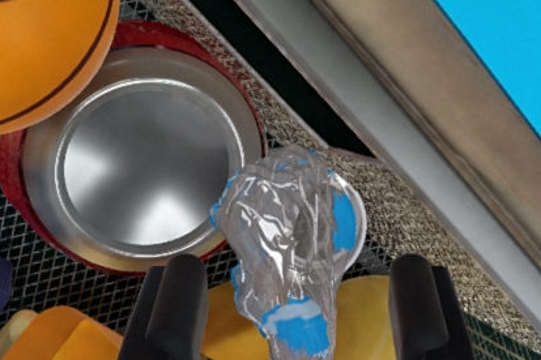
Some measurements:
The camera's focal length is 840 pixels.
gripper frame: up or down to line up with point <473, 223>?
up
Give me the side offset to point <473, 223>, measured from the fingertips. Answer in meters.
0.041 right
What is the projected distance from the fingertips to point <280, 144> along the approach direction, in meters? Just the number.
0.068
